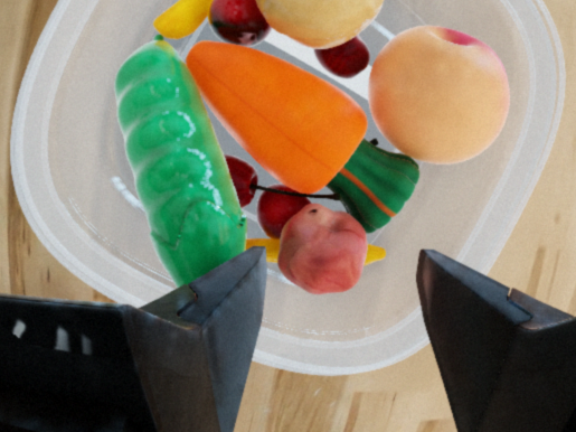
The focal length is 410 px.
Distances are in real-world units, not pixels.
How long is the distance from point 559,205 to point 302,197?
0.152m

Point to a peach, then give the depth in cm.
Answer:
[464, 112], 11.8 cm

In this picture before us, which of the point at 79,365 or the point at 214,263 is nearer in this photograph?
the point at 79,365

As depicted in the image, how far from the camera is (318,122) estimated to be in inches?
4.96

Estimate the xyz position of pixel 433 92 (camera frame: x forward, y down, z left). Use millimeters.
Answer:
(118, -39, -45)

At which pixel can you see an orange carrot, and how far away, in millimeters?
(285, 132), 128 millimeters

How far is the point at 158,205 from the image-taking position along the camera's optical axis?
11.4 centimetres

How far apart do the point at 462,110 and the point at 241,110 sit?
70mm

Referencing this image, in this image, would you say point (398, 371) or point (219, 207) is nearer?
point (219, 207)

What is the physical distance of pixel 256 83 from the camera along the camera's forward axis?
0.126 m

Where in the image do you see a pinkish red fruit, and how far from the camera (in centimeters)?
(321,254), 12.8 centimeters

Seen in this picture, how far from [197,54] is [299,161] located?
52 millimetres

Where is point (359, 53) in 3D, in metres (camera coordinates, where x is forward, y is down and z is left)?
(0.143, -0.061, -0.026)

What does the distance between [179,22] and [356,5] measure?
0.066 meters

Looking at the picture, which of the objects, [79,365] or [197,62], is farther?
[197,62]

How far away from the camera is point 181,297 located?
7.3cm

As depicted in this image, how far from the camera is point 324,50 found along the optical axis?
0.144 metres

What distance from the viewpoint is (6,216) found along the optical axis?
15.7 centimetres

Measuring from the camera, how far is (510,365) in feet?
0.196

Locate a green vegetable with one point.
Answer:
(163,153)

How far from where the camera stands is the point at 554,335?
0.049 meters
